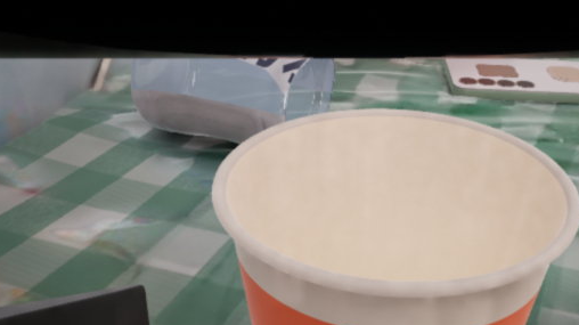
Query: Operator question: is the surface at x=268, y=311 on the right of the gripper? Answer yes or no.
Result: no
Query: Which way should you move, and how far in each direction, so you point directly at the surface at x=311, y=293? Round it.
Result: left by 1 centimetre and up by 0 centimetres
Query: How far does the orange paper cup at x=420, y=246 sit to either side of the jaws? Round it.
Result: right by 2 centimetres
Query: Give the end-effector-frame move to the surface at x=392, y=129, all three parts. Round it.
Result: right by 1 centimetre, up by 2 centimetres and forward by 8 centimetres
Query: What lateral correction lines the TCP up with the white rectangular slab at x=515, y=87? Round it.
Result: right by 12 centimetres
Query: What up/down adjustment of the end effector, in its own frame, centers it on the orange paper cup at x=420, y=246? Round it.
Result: down by 2 centimetres
